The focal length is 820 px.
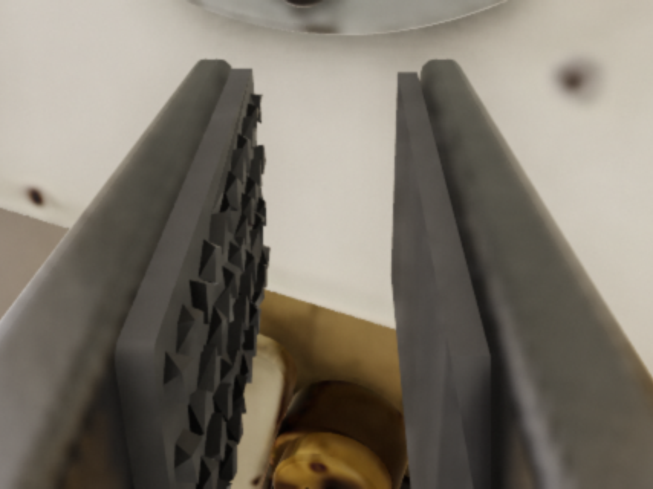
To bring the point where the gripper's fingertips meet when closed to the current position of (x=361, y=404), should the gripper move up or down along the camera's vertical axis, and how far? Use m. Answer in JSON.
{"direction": "down", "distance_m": 0.065}

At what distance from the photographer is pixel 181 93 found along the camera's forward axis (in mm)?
74

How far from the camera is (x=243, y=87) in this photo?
3.05 inches

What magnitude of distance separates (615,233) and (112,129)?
0.277 feet

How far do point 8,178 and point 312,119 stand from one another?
0.065 metres

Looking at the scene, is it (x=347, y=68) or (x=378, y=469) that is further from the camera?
(x=378, y=469)

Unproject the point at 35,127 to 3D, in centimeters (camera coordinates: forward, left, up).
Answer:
(14.7, 5.2, 2.1)

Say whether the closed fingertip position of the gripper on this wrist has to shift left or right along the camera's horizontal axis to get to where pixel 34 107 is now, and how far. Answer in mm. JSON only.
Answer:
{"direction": "left", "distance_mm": 52}

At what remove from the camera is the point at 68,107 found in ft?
0.466

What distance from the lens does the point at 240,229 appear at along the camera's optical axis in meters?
0.071

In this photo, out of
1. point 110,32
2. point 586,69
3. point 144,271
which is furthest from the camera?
point 110,32

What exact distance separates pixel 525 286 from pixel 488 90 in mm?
77

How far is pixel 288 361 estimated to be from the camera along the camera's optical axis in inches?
11.54

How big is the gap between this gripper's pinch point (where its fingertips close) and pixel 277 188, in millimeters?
48

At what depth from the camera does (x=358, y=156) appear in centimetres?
12.8

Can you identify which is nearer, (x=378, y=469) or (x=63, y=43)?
(x=63, y=43)

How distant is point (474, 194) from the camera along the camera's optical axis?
0.180 feet

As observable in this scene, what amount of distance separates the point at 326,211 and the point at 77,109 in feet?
0.155

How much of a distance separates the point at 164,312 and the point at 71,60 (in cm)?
10.5

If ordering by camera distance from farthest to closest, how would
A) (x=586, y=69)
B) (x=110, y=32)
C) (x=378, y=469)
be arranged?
(x=378, y=469) → (x=110, y=32) → (x=586, y=69)

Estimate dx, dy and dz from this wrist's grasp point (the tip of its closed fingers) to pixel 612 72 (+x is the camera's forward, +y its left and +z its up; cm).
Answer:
(1.9, -3.8, 1.6)

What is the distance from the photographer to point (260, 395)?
28.9 centimetres

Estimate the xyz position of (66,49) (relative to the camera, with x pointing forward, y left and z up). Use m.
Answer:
(0.136, 0.043, 0.032)

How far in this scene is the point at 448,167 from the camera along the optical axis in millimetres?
61

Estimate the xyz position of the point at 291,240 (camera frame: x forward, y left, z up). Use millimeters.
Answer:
(141, 6, 1)

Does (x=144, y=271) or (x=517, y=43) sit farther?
(x=517, y=43)
